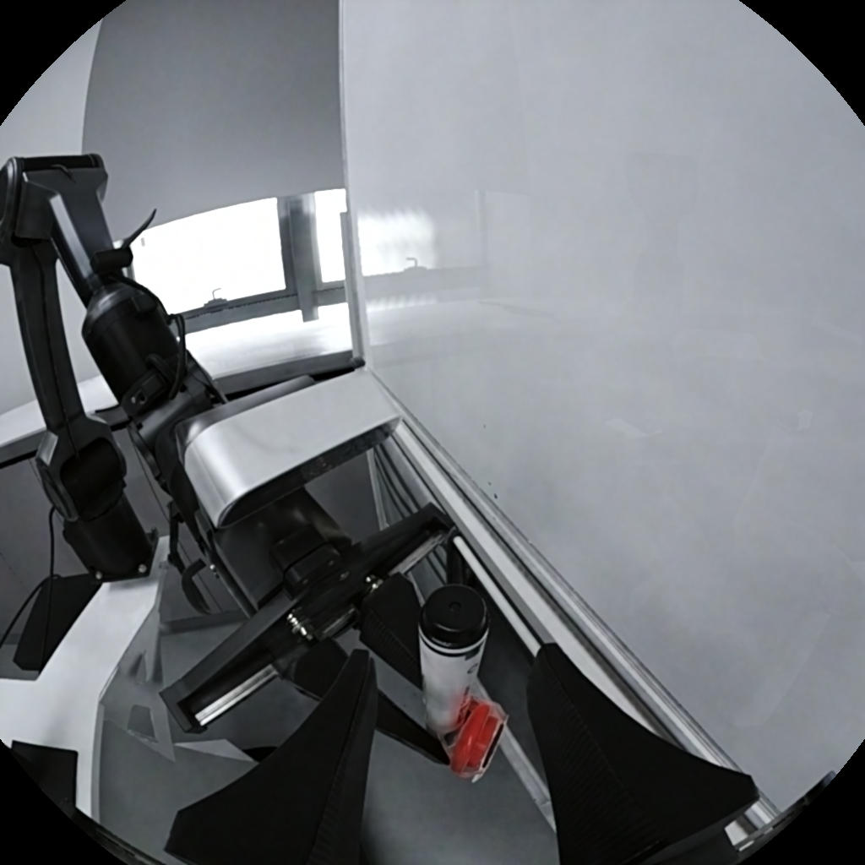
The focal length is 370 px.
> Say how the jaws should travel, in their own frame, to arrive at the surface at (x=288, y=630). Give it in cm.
It's 6.6 cm left, 2.1 cm down and 3.5 cm forward.
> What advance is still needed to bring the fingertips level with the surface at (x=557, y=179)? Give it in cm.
8.5 cm forward.
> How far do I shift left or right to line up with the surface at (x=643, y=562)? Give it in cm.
I'd say 9.3 cm right.
